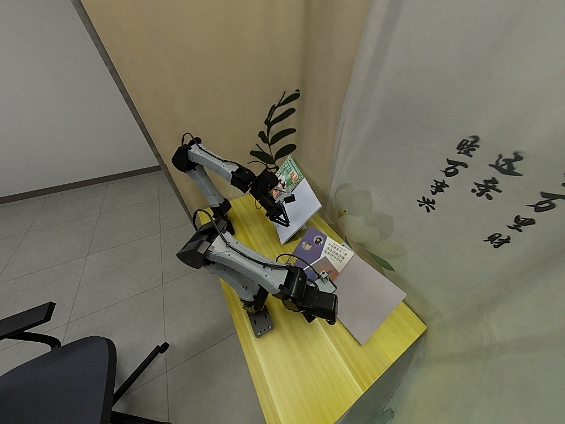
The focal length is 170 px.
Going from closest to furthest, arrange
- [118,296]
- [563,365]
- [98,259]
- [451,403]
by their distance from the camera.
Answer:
1. [563,365]
2. [451,403]
3. [118,296]
4. [98,259]

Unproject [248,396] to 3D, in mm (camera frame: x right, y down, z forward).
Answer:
(-196, 1065, 1003)

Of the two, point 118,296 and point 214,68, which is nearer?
point 214,68

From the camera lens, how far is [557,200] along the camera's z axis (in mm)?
303

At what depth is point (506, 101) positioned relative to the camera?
0.31 meters

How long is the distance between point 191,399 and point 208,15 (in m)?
1.78

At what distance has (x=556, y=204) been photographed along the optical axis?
0.31m

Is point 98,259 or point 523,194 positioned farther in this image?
point 98,259

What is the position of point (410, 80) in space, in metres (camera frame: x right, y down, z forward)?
(0.313, -0.320, 0.424)

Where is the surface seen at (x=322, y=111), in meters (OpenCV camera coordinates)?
(0.153, -0.386, 0.666)

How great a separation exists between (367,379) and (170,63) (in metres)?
1.21

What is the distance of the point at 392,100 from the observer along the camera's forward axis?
470mm

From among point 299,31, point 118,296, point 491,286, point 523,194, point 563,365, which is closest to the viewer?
point 563,365

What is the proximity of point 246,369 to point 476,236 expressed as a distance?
1329mm

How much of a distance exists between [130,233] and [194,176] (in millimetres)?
1655

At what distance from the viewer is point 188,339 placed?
1.18 meters

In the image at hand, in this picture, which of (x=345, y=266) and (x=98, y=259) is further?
(x=98, y=259)

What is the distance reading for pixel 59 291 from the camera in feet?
4.53

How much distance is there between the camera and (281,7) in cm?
62.9

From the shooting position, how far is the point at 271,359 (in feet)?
1.82

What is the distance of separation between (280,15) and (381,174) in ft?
2.27

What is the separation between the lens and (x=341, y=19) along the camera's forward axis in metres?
0.49

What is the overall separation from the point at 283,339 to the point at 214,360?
2.797 ft
